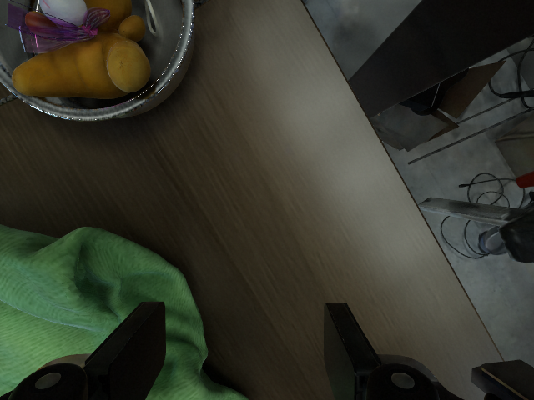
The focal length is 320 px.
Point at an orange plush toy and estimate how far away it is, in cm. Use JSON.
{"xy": [85, 69], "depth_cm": 14.1}
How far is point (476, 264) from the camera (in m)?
0.901
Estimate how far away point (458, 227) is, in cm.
89.2
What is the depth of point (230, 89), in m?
0.174
